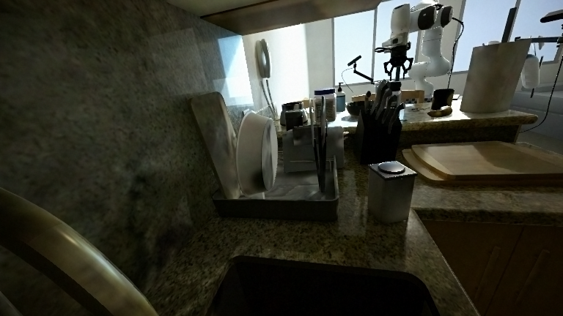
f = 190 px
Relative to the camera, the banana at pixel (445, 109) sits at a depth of 902 millimetres.
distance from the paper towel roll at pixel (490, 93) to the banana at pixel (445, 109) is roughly 164 millimetres
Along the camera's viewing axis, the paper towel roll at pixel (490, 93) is 838 millimetres out.
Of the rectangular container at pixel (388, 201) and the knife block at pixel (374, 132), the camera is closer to the rectangular container.
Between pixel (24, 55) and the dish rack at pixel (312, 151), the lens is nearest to pixel (24, 55).
